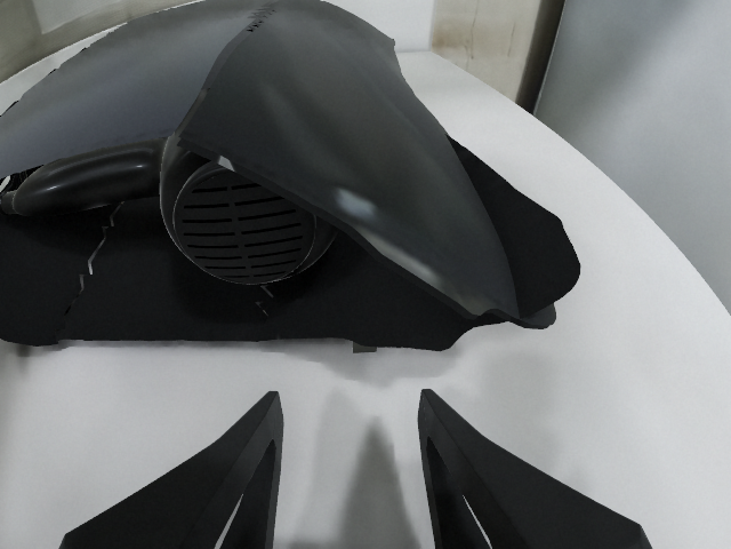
depth of the spot at <270, 512> = 7.9 cm.
how much farther the spot at <90, 294> is than the spot at <399, 233> = 7.3 cm.
the spot at <374, 101> depth (from camera) = 12.3 cm.
closer to camera (the spot at <508, 65> vs the spot at <404, 189>) = The spot at <404, 189>.
the spot at <107, 231> depth value = 19.2 cm.
est. distance the spot at <399, 233> to the spot at <90, 294> = 18.2 cm.
